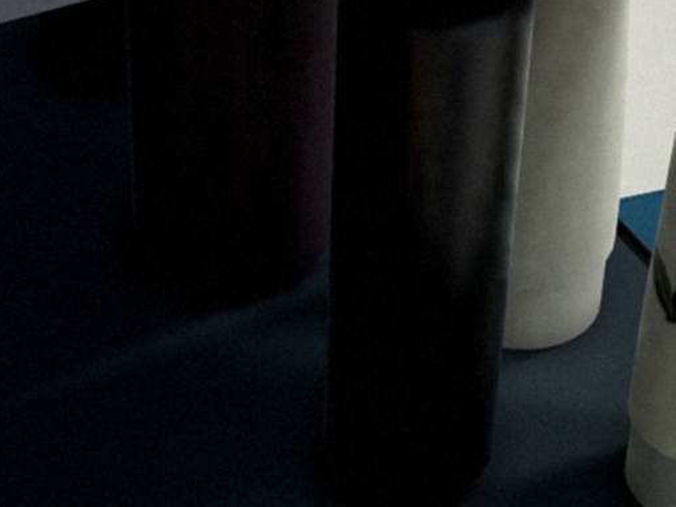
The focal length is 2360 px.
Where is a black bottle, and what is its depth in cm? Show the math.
Position in the image: (415, 206)
Opposite edges: (331, 209), (514, 218)
Size in pixels = √((514 − 331)² + (218 − 209)²) = 183 px
Physical size ≈ 4.3 cm
Distance = focal length × physical size / size in pixels = 2360 × 4.3 / 183 = 55.5 cm
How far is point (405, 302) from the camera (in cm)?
55.6
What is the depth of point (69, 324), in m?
0.66
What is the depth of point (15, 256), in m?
0.68
